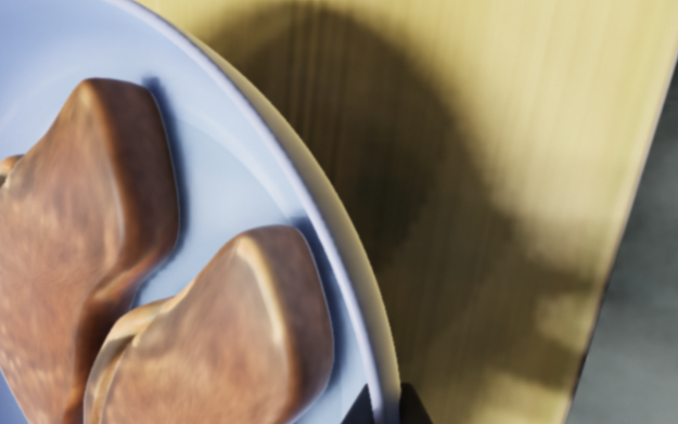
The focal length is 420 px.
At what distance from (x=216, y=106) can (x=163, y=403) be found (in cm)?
8.4

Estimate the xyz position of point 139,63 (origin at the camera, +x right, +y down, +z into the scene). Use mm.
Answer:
(-56, -42, 137)

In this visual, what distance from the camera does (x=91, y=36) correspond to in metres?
0.138

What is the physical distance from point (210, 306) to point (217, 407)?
28 millimetres

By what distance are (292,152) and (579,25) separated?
3.59 inches

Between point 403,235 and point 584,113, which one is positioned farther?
point 403,235

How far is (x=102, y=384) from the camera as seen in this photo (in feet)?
0.458

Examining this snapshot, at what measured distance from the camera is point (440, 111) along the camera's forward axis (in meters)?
0.139

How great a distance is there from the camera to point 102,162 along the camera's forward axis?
0.126 m

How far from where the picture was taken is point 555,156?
120 millimetres

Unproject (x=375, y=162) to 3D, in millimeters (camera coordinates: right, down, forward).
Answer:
(15, -18, 154)

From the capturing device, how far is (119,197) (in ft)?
0.412

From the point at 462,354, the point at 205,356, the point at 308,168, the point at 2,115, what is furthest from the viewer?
the point at 2,115

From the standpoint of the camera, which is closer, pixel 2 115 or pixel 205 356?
pixel 205 356

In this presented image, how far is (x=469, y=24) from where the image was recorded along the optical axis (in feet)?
0.430

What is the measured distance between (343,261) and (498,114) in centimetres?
8.0

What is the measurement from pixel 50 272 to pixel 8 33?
72 millimetres

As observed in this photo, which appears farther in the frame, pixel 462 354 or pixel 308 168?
pixel 462 354

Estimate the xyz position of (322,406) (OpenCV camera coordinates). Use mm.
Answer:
(-4, 56, 119)

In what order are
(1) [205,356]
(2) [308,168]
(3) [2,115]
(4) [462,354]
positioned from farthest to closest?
(3) [2,115]
(4) [462,354]
(1) [205,356]
(2) [308,168]

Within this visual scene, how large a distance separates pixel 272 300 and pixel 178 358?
3.7cm

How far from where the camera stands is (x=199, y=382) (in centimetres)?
11.4

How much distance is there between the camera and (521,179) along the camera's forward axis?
0.126 meters
